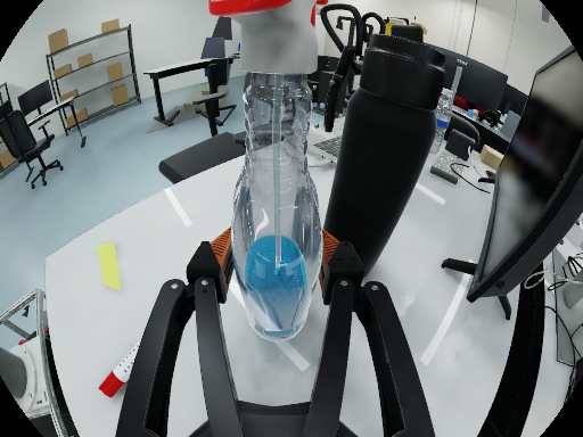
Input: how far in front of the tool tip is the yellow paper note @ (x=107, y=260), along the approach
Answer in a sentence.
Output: The approach depth from the fingertips to the yellow paper note @ (x=107, y=260) is about 39 millimetres.
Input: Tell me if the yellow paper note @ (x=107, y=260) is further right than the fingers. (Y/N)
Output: N
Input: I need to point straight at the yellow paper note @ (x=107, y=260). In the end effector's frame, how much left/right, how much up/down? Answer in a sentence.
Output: The sideways and vertical offset from the gripper's axis to the yellow paper note @ (x=107, y=260) is 256 millimetres left and 66 millimetres down.
